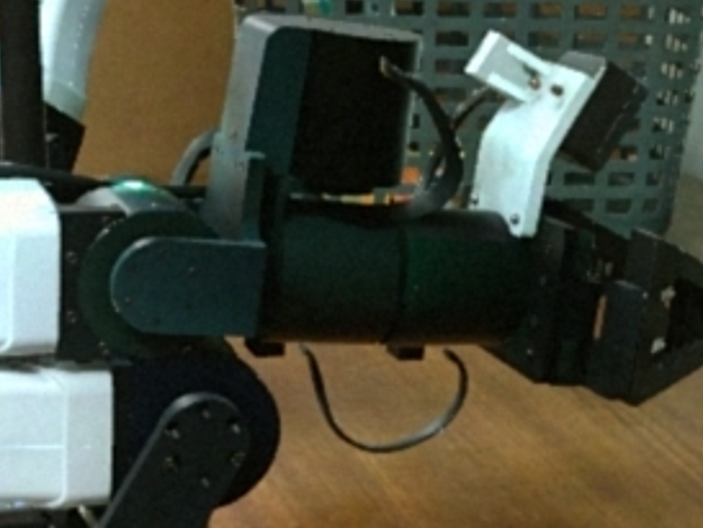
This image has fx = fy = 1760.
Depth check: which is nearer the camera, point (634,521) or point (629,341)? -> point (629,341)
i need the depth for point (423,132)
Give it in cm. Number only. -> 140
What distance is point (693,160) from the camera at, in cm? Number only. -> 181
Point (588,292) and point (688,99): which is further from the camera? -> point (688,99)
How far is point (207,163) from me, looking through this camera, in cm? Number only. -> 177
Straight-line distance, point (693,160) to point (634,521), in cm? Number only. -> 94
